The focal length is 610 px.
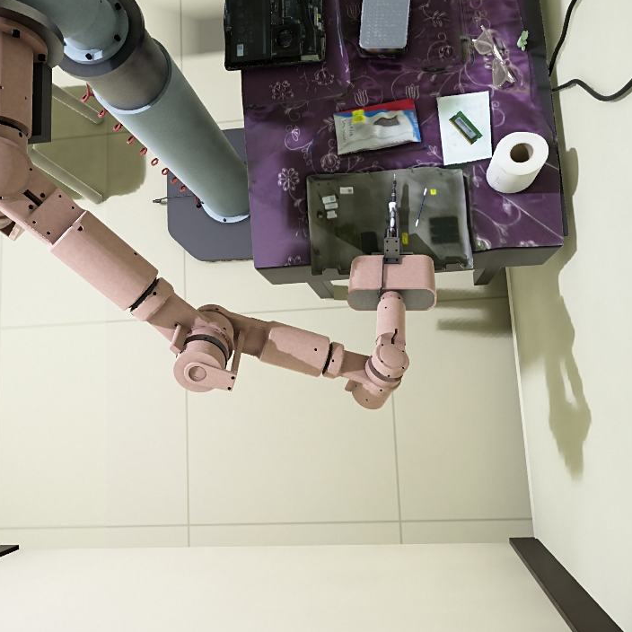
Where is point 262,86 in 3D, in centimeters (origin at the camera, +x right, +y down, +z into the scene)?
(-11.3, -48.6, 128.5)

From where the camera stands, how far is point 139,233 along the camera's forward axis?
6.864 feet

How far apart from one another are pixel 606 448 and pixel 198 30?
188.7 cm

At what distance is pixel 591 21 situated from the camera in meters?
1.009

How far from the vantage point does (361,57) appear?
126.4 cm

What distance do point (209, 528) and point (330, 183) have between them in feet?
4.045

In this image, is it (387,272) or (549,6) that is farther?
(549,6)

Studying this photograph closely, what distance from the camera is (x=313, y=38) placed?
1.266 meters

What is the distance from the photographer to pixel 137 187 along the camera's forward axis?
6.936 ft

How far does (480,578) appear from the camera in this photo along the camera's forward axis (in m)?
1.483

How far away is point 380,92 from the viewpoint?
1.248m

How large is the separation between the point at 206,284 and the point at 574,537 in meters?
1.308

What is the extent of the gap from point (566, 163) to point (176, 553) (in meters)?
1.531

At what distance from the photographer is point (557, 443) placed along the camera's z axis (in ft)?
4.811

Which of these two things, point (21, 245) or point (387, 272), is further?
point (21, 245)

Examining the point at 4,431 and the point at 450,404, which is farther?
the point at 4,431

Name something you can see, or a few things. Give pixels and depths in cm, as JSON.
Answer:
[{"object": "white notepad", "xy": [477, 110], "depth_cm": 121.1}, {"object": "green memory stick", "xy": [463, 127], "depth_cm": 120.8}, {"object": "white paper roll", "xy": [517, 171], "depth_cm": 108.7}]

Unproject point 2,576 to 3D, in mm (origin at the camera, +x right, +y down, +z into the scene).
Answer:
(-869, 722, 1695)
